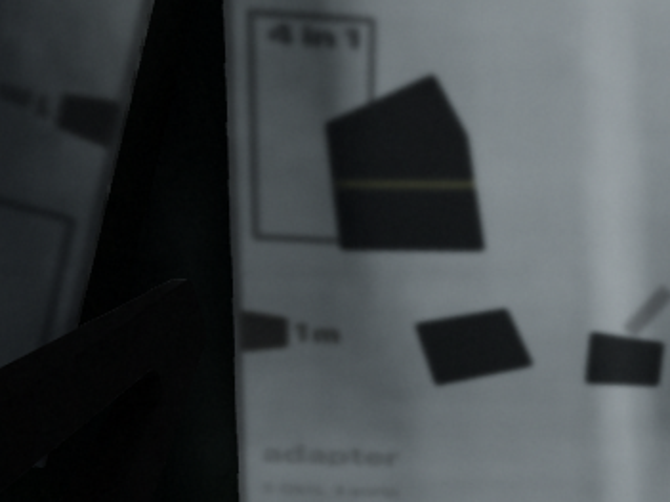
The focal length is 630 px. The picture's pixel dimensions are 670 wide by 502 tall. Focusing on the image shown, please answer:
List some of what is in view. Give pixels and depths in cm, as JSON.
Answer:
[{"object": "white box", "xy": [495, 193], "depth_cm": 11.2}]

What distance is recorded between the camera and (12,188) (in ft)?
0.432

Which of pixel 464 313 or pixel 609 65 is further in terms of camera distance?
pixel 464 313

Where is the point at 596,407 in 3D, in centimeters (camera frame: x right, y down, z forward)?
(5.3, 3.2, 12.0)

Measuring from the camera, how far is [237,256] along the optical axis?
0.128 metres

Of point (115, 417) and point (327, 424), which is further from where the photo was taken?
point (327, 424)

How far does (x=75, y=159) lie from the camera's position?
12.8 cm

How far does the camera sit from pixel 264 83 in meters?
0.116

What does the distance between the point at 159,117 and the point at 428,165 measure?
0.183 feet

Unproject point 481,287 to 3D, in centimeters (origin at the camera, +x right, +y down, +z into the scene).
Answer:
(2.9, 0.7, 11.8)

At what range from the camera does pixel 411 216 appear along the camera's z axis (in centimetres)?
11.7

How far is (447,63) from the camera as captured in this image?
0.106 m

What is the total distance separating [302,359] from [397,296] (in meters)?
0.023

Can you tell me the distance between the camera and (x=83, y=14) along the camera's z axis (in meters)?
0.119

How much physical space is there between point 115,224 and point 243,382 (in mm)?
39

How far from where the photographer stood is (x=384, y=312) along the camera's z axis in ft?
0.410

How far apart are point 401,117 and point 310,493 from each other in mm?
80
